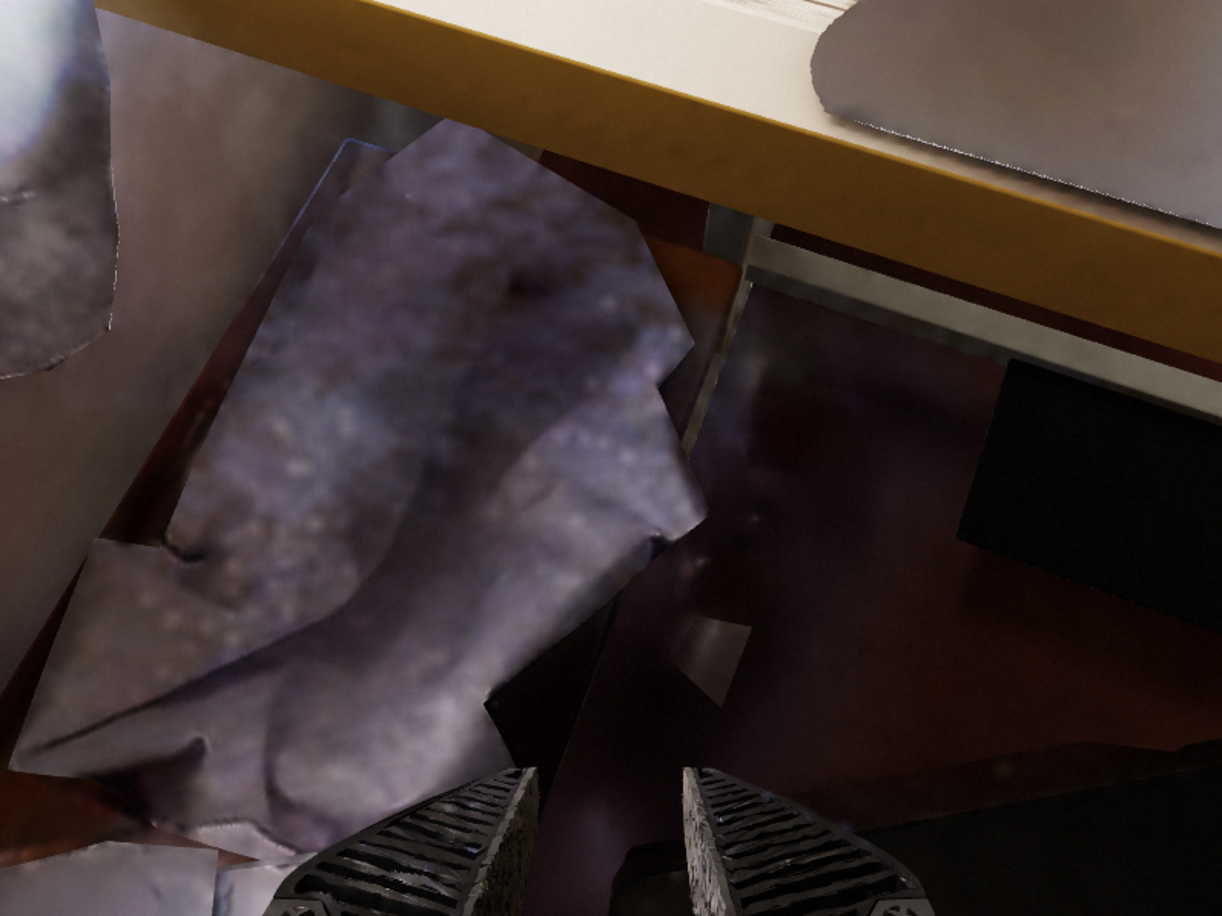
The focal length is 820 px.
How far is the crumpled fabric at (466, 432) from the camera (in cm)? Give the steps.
True span ~ 42.4 cm
Opposite edges: (189, 839), (618, 210)
Span in the image = sqrt((618 - 189)**2 + (839 - 210)**2) = 761 px
Distance from the camera = focal length * true span / span in the image = 820 * 42.4 / 761 = 45.7 cm
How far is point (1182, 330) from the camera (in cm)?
19.9
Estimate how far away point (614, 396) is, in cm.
51.0
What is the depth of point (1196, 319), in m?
0.19
